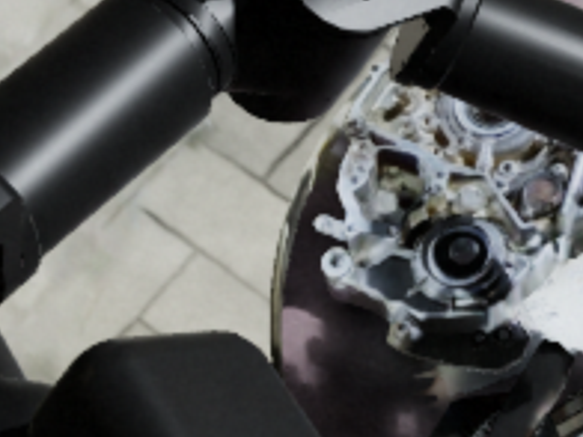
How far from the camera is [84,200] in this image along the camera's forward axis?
1.389 meters

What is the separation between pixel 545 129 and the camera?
1526 mm

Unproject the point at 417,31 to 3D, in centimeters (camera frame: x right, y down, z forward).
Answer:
(7.0, -10.4, 150.3)

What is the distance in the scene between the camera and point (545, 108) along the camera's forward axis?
1.511 meters

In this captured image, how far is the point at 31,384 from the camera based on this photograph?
126.0cm

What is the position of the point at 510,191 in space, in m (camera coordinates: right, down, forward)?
(0.152, -0.019, 1.885)

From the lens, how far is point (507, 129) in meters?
1.899

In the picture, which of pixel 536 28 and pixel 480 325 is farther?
pixel 480 325

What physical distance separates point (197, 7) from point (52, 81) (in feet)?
0.317

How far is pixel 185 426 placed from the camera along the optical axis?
1.120 m

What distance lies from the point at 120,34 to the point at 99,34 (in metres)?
0.011

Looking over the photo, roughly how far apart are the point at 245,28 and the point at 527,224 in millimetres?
456

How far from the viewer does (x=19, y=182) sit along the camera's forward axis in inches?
53.47

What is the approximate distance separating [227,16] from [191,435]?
0.379 m

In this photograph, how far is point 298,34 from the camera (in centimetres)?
143.6

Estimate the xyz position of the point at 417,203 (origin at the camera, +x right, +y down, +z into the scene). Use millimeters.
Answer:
(87, -10, 1870)

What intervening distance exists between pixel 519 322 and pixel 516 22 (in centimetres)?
41.8

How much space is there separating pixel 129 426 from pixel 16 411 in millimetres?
135

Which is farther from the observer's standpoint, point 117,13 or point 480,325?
point 480,325

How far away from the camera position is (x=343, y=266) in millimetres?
1872
